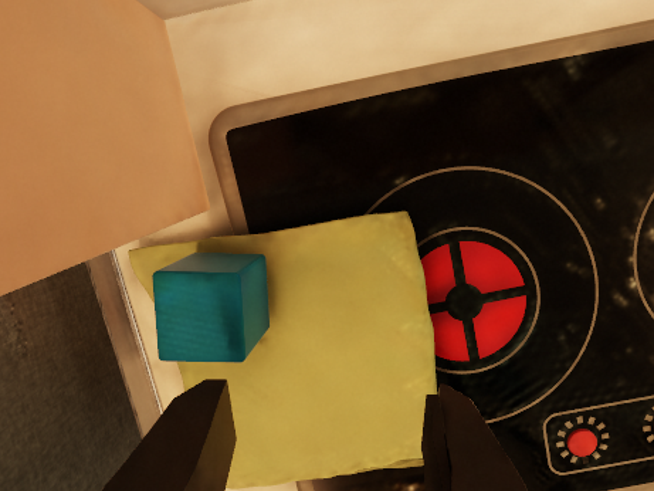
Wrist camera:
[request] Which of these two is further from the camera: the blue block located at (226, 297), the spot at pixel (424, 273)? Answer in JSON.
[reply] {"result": "spot at pixel (424, 273)"}
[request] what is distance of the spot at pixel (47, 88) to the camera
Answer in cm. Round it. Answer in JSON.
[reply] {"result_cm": 9}
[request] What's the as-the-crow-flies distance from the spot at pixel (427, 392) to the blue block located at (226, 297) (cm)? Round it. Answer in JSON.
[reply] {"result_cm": 9}
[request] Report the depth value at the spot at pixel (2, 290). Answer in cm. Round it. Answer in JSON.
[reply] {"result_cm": 8}
